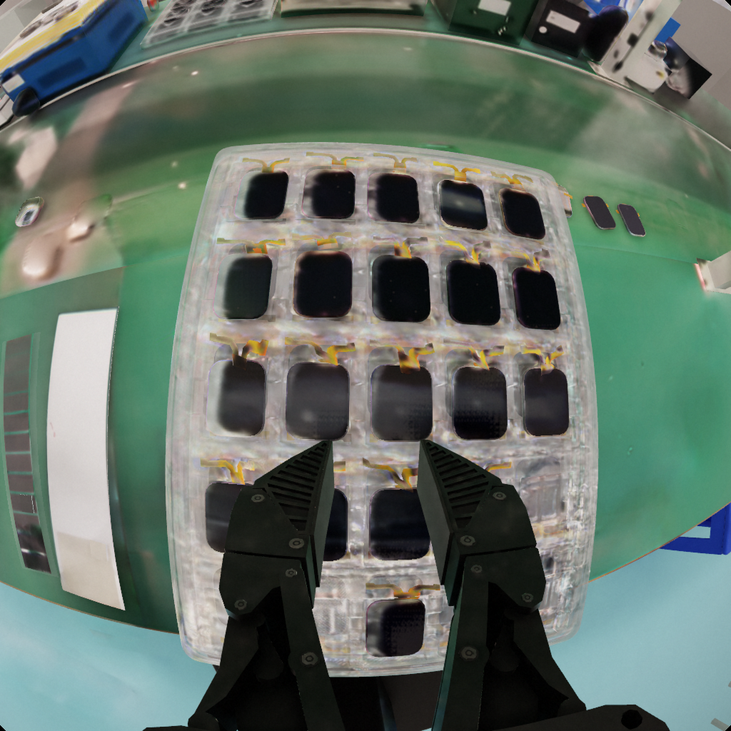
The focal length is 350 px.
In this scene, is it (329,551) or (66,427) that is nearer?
(329,551)

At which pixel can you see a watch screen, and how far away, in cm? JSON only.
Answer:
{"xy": [400, 617], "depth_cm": 17.7}

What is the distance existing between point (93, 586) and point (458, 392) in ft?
1.165

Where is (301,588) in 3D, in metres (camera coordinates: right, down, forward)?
(-0.016, 0.054, 0.073)

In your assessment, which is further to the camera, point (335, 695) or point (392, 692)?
point (392, 692)

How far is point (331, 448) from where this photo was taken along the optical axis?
153mm

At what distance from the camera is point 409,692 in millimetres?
544

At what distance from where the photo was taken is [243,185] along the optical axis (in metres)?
0.224

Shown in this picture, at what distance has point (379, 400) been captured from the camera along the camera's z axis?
0.201 metres

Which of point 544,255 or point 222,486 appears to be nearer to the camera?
point 222,486

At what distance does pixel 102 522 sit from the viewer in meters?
0.223

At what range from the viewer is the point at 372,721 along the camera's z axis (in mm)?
358

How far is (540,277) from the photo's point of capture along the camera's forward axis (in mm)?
225

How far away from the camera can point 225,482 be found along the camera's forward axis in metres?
0.186

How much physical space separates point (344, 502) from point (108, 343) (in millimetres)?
243

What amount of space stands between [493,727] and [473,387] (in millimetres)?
180

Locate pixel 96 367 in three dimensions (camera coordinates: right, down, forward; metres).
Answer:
(-0.237, 0.002, 0.248)

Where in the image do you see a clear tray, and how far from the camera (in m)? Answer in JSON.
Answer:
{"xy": [562, 490], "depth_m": 0.199}

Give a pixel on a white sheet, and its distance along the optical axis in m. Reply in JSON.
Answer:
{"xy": [83, 465], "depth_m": 0.231}

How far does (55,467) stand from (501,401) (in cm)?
37.7
